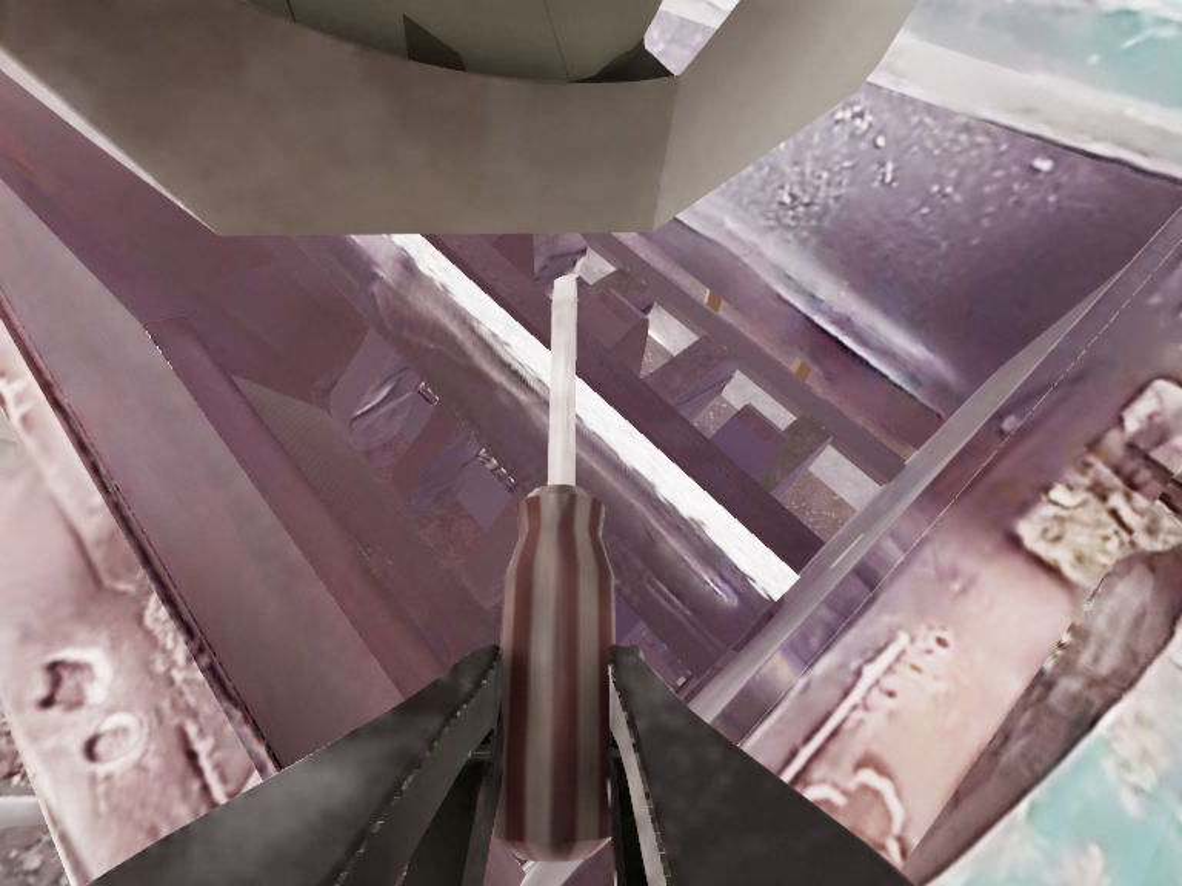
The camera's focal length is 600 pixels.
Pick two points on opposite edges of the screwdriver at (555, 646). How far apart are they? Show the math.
Physical size ≈ 11.5 cm
Edges: (551, 862), (564, 275)
Size in the image = √((564 − 551)² + (862 − 275)²) = 587 px
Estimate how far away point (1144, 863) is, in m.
0.229
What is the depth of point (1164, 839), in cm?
23.1
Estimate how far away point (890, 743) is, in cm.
17.5
